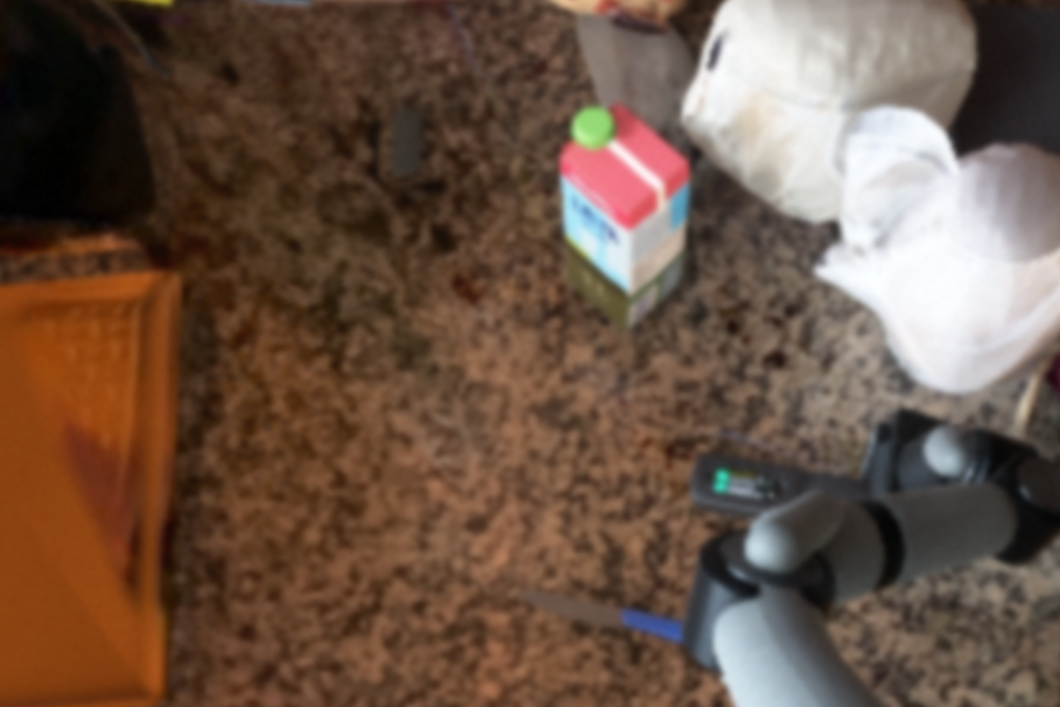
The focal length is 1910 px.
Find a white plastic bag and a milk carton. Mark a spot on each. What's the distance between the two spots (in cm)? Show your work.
White plastic bag: at (977, 257), depth ≈ 151.7 cm
Milk carton: at (645, 208), depth ≈ 152.3 cm
Gap in the image plane ≈ 26.8 cm
Depth gap = 152.3 - 151.7 = 0.6 cm
Total distance = √(gap in the image plane² + depth gap²) = √(26.8² + 0.6²) = 26.8 cm
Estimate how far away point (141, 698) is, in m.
1.523
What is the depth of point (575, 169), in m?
1.525
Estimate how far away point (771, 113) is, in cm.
163.0
